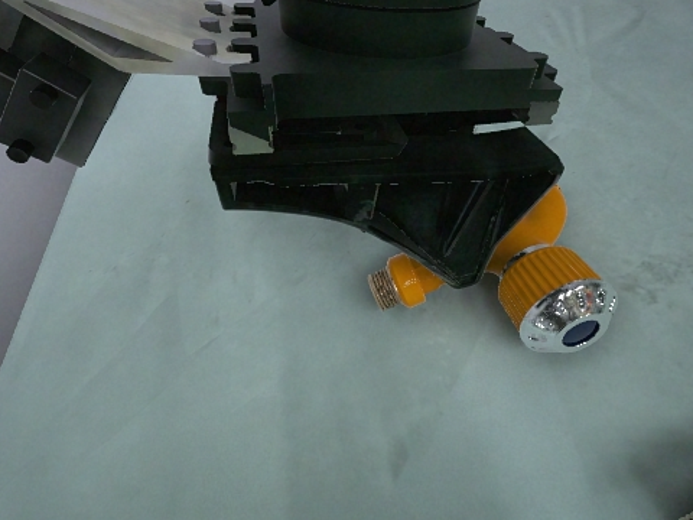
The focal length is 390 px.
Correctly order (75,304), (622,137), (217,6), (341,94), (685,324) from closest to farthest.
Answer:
1. (341,94)
2. (217,6)
3. (685,324)
4. (622,137)
5. (75,304)

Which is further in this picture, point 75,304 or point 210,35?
point 75,304

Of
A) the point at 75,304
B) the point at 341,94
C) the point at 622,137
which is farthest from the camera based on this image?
the point at 75,304

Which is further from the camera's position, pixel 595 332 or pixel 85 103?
pixel 595 332

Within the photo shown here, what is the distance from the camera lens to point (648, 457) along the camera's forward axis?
13.0 centimetres

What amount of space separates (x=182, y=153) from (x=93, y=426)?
24.8 centimetres

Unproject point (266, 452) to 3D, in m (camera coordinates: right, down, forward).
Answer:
(-0.037, 0.091, 0.185)

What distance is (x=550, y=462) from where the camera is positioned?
0.461ft

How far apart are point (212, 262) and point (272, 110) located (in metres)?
0.209

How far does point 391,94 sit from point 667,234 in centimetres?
16.3

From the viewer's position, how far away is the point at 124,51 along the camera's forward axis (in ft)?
0.318

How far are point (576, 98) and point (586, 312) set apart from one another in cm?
17.6

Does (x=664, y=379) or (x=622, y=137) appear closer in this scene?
(x=664, y=379)

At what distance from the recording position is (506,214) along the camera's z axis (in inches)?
5.58

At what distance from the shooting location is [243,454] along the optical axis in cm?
18.9

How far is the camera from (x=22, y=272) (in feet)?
1.306

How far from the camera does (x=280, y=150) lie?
0.095 metres

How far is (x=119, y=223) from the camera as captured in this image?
0.351 m

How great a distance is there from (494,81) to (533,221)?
0.098 metres

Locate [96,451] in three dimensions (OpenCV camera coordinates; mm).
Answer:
(-136, 105, 223)

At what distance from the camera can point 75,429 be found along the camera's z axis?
23.7 cm

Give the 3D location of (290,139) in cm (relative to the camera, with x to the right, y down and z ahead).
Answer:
(-1.4, -3.1, 10.0)

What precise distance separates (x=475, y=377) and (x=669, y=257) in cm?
10.4
